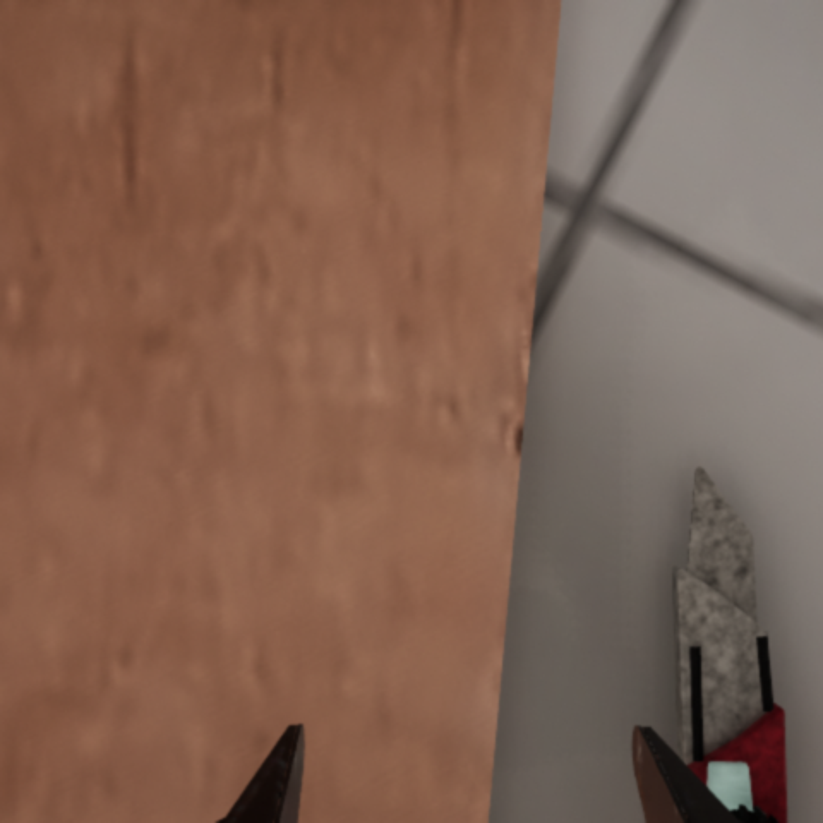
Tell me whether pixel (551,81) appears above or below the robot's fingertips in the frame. Pixel (551,81) appears above the robot's fingertips in the frame.
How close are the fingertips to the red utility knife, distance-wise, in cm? Around 8.5cm, I'd say.
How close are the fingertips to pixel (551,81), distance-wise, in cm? Around 14.4cm, I'd say.
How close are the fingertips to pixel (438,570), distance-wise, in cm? Around 6.9cm, I'd say.
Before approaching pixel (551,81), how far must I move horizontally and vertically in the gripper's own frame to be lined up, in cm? Go 2.3cm to the right and 9.4cm up.
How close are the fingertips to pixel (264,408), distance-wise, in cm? Around 9.4cm, I'd say.
